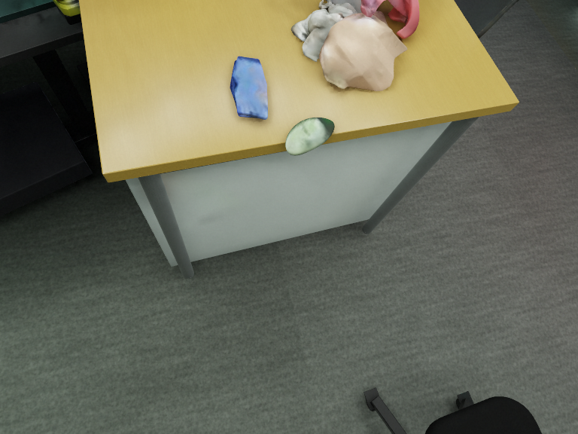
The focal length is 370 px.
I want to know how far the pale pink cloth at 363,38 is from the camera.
30.7 inches
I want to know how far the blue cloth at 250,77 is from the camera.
30.2 inches
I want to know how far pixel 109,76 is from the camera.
29.2 inches
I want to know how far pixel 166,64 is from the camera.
30.5 inches
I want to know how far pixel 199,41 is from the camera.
31.9 inches
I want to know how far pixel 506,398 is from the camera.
37.3 inches
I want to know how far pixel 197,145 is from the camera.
27.8 inches
